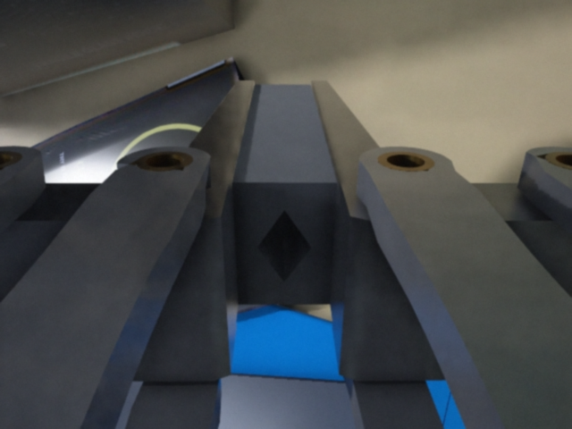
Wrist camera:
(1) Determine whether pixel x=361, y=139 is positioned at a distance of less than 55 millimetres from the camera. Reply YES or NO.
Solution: NO.
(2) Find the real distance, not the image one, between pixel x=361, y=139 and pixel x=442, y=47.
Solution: 93 millimetres.
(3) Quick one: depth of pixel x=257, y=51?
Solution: 175 millimetres.
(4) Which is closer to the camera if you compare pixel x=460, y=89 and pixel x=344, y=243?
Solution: Pixel x=344, y=243.
